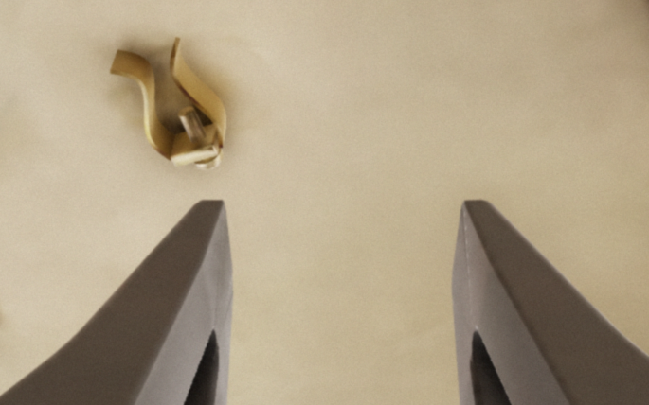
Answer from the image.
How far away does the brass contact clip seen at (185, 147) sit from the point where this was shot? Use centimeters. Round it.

13

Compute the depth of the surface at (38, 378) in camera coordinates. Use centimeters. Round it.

6

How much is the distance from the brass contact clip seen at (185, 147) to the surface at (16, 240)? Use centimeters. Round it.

4

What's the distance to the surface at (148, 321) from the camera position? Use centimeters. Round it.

7

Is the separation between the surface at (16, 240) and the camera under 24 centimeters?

Yes

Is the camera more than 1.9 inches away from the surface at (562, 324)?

Yes

